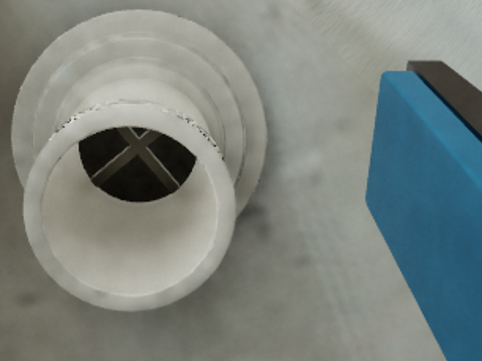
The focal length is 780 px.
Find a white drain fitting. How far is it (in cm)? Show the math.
Location: (107, 62)
Edges: (19, 179), (267, 138)
Size in pixels = √((267 − 19)² + (179 − 138)²) = 251 px
Physical size ≈ 5.0 cm
Depth = focal length × physical size ÷ size in pixels = 780 × 5.0 ÷ 251 = 15.5 cm
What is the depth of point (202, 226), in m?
0.12
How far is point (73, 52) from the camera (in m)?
0.15
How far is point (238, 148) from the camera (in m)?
0.15
